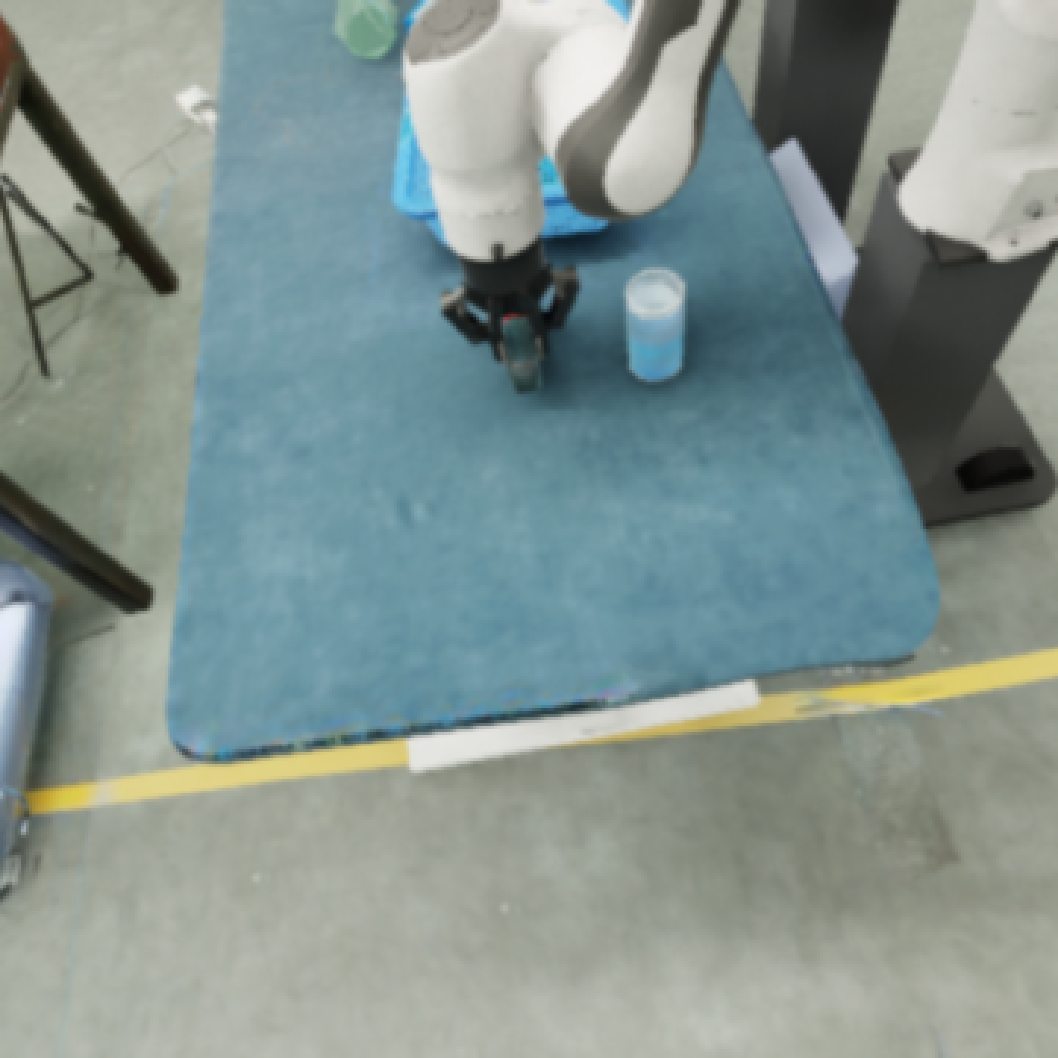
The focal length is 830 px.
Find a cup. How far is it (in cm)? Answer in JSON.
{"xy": [648, 304], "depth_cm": 81.9}
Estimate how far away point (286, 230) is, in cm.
106.6
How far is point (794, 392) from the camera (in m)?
0.816
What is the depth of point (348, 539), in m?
0.829
